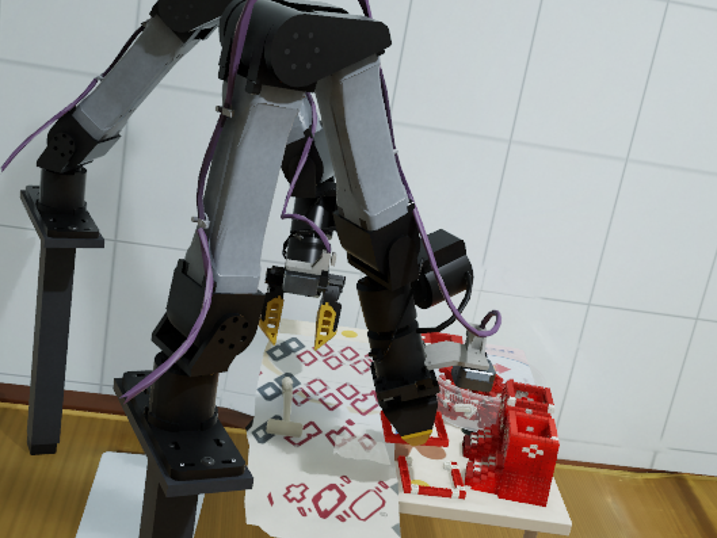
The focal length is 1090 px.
Prompt: From where this photo was taken, how far away is the small white plastic mallet at pixel column 285, row 430?
Options: 1.31 m | 0.67 m | 2.55 m
Response: 1.31 m

Prompt: For this image, determine the depth of the spot at column 366, row 174.
Options: 1.05 m | 2.16 m
Response: 1.05 m

Prompt: Who's closer to the camera, the spot at column 298, row 351 or the spot at column 470, row 359?
Options: the spot at column 470, row 359 | the spot at column 298, row 351
Response: the spot at column 470, row 359

Prompt: how far away is the spot at column 378, row 114 from the camera in this shot
Options: 1.04 m | 0.59 m | 3.25 m | 1.84 m
Response: 1.04 m

Prompt: Which would the camera see as farther away: the spot at column 100, row 137 or the spot at column 391, row 389?
Options: the spot at column 100, row 137 | the spot at column 391, row 389
Response: the spot at column 100, row 137

Prompt: Distance between the small white plastic mallet at pixel column 285, row 430 and the spot at column 470, row 359 please
Options: 0.67 m | 0.27 m | 0.42 m
Response: 0.27 m

